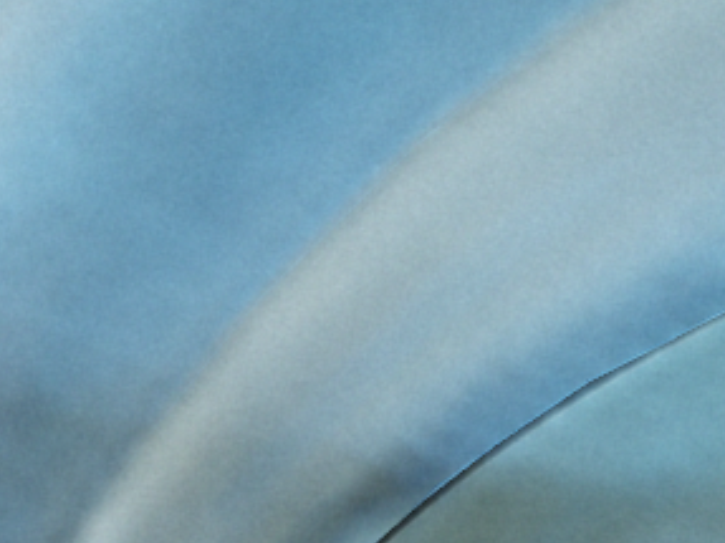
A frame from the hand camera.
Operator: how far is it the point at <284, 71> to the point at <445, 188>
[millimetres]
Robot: 13 mm
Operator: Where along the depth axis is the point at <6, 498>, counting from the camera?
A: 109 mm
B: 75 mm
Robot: B
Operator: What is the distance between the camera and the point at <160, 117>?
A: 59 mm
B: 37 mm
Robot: A
